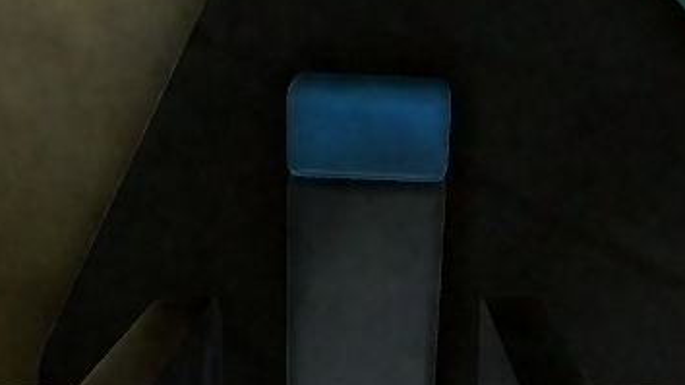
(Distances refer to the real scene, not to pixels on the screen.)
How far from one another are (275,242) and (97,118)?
1.19 inches

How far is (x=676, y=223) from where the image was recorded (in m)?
0.119

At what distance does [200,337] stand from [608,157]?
0.169ft

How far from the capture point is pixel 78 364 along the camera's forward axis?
13.2 centimetres

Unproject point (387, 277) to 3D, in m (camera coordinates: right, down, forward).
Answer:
(0.005, 0.010, 0.116)

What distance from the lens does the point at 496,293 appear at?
0.407ft

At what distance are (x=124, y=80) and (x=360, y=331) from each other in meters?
0.045

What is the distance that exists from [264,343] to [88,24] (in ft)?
0.153

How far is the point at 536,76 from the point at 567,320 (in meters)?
0.032

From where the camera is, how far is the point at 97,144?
134 mm

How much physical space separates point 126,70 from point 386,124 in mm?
40

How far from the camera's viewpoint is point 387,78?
0.111 metres

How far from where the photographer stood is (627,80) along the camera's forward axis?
0.112 metres

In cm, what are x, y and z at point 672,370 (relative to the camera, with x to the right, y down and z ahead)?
(4.2, 2.3, 12.7)

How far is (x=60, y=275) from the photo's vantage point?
0.142 meters

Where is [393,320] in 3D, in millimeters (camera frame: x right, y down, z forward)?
(6, 15, 118)

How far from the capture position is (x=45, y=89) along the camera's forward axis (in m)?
0.131

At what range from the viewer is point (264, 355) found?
5.11 inches
